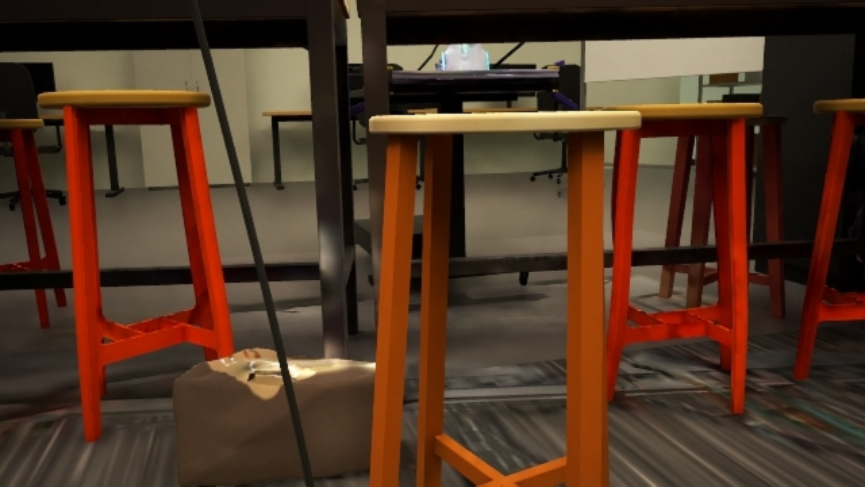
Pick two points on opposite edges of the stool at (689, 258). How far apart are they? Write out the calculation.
True size: about 26.7 cm
Edge pixels: (613, 258), (747, 258)
Size in the image = 747 - 613 = 134 px
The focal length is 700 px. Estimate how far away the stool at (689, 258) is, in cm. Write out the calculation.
Depth = focal length * true size / size in the image = 700 * 26.7 / 134 = 139.5 cm
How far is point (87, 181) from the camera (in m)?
1.370
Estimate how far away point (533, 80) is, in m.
2.228
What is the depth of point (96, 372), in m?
1.395
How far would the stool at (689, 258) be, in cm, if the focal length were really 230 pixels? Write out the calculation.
Depth = focal length * true size / size in the image = 230 * 26.7 / 134 = 45.8 cm
